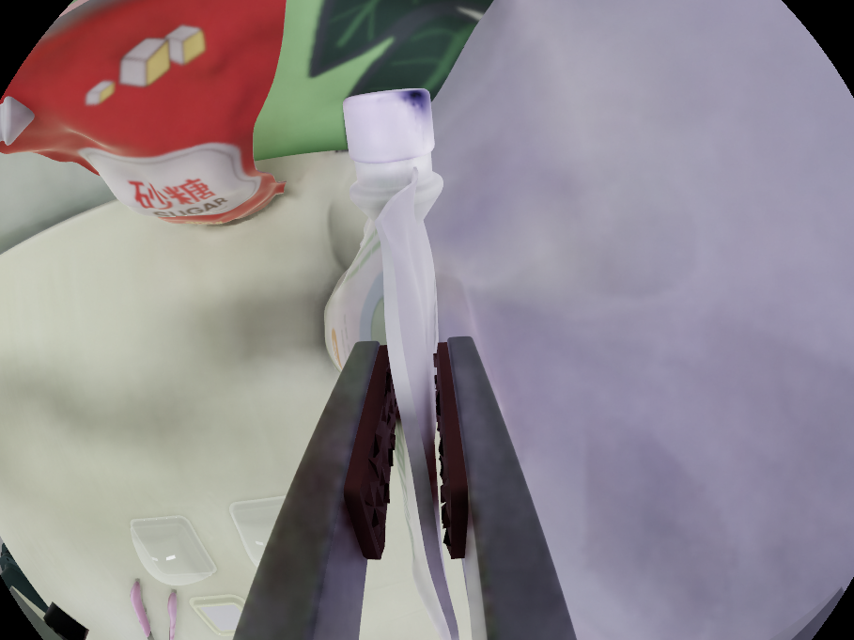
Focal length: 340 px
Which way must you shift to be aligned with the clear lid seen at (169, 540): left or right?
For the clear lid seen at (169, 540), it's left.
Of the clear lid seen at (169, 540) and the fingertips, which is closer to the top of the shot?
The fingertips are closer to the top edge than the clear lid seen at (169, 540).
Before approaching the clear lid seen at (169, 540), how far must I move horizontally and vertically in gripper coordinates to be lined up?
The gripper should go 210 mm to the left and 191 mm down.
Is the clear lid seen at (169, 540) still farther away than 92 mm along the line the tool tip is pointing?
no
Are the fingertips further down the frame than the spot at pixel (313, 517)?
No.
